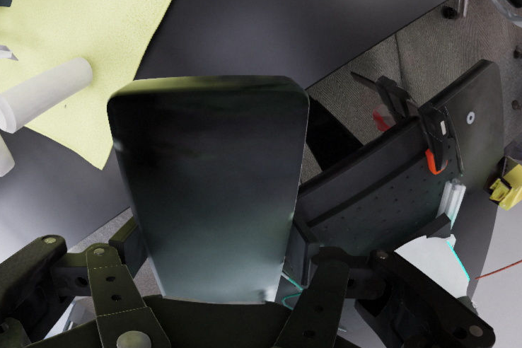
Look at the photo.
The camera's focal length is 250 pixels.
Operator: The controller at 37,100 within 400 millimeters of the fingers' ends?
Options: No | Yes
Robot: Yes
